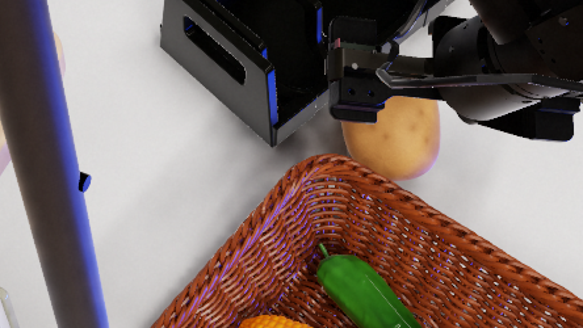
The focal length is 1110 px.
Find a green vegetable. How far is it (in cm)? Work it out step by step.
Location: (364, 290)
Endpoints: (346, 314), (383, 279)
Size in pixels = √((383 − 346)² + (314 − 279)²) = 51 px
Real size ≈ 3.1 cm
Distance from the camera = focal length × real size ÷ size in pixels = 1110 × 3.1 ÷ 51 = 67.5 cm
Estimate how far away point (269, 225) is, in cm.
65.6
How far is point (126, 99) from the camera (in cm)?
77.9
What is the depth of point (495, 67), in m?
0.57
